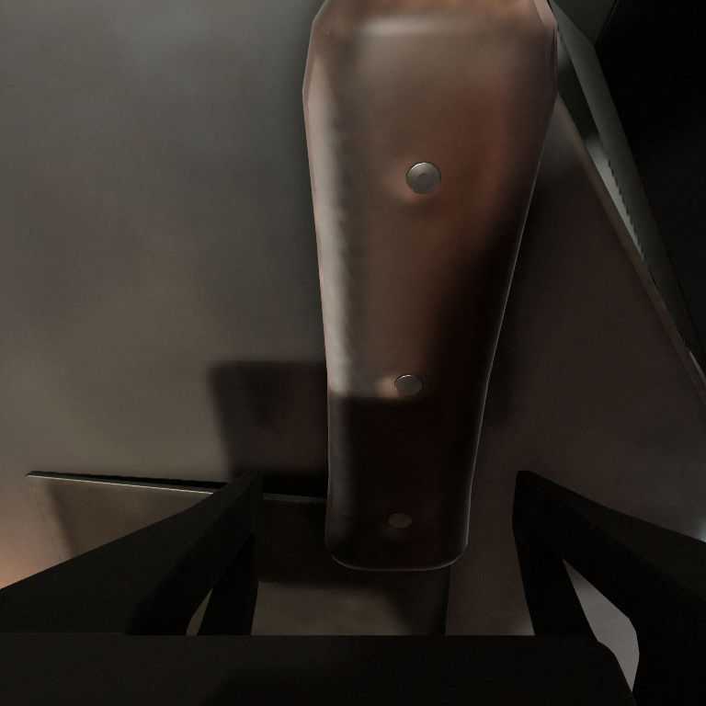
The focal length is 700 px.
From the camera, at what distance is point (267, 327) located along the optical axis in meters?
0.142

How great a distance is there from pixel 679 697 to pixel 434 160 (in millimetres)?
75

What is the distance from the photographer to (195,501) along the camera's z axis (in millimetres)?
170

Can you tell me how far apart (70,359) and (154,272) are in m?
0.031

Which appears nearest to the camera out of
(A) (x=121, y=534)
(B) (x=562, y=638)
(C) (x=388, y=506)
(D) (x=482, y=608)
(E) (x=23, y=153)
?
(B) (x=562, y=638)

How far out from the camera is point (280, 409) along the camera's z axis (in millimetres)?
156

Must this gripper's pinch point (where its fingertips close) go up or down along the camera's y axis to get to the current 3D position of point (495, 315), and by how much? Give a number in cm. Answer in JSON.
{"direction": "up", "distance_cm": 3.8}

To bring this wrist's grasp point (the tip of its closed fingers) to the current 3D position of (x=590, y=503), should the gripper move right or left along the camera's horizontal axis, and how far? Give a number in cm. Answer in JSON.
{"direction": "right", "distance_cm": 3.3}

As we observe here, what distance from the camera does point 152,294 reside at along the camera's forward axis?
5.39 inches

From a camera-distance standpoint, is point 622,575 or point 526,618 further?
point 526,618

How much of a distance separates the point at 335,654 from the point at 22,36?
0.100 meters

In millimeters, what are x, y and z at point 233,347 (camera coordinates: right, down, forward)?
(-25, -1, 145)

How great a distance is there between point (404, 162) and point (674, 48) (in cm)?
62.3

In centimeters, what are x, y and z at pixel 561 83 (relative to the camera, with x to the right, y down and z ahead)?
(26.0, -33.7, 87.7)

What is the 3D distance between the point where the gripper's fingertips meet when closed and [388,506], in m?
0.005

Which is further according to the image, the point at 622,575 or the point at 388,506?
the point at 388,506

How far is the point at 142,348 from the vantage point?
0.146m

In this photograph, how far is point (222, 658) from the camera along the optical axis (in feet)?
0.233

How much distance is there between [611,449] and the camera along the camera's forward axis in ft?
0.534

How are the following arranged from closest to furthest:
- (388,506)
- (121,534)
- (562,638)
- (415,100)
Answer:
(562,638) < (415,100) < (388,506) < (121,534)

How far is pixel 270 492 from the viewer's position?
17.4cm

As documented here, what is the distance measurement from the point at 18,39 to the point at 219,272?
0.049 meters

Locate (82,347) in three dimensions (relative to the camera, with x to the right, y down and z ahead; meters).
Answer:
(-0.056, -0.001, 0.145)

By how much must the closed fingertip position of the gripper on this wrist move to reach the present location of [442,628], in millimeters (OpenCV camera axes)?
(18, 47, 46)

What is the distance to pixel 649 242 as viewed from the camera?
85.4cm

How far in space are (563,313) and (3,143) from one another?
0.106 m

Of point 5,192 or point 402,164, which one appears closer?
point 402,164
